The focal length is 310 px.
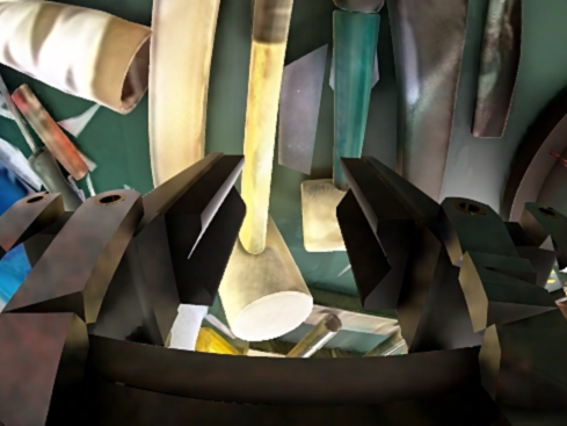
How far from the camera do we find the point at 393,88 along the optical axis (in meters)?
0.17

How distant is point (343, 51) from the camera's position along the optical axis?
13.2 cm

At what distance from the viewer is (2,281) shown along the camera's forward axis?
163 mm

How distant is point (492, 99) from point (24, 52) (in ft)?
0.86

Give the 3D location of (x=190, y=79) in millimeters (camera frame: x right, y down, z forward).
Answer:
(-46, -66, 141)

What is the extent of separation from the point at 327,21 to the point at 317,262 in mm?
200

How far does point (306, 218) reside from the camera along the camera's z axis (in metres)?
0.18

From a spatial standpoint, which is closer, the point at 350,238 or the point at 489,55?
the point at 350,238

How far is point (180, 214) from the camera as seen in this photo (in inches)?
2.21

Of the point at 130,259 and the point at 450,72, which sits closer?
the point at 130,259

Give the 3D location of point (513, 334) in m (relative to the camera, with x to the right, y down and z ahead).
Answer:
(0.019, 0.010, 0.019)

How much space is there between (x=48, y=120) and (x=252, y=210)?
0.16 m

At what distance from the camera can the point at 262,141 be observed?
0.14m

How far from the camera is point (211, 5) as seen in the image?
0.12 metres

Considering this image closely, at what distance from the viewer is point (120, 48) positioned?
11.5 cm

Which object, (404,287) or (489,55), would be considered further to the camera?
(489,55)

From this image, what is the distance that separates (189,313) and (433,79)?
11.37 inches
